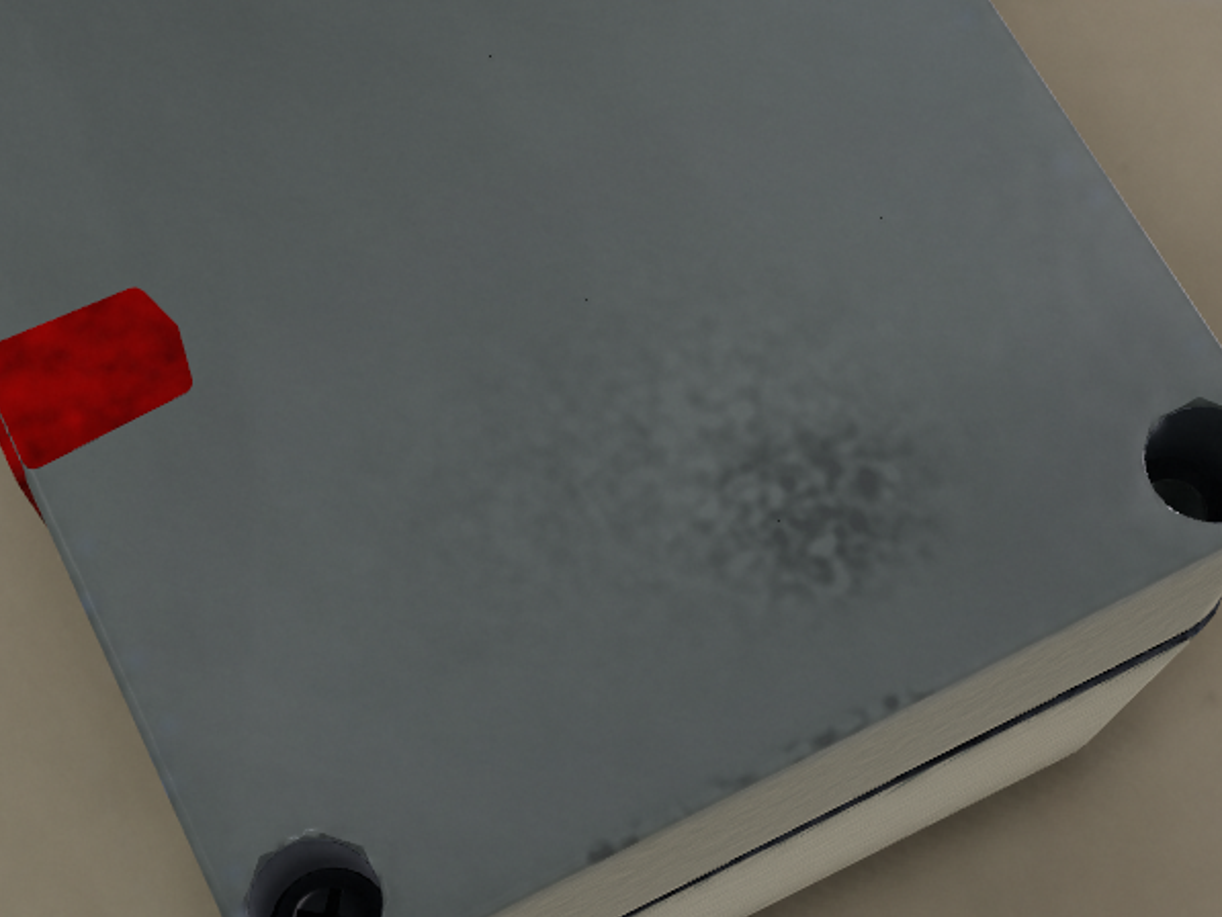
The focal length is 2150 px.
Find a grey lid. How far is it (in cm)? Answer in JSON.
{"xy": [443, 408], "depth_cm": 13.9}
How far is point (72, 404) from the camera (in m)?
0.140
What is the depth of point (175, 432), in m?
0.139
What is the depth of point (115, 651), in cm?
13.4
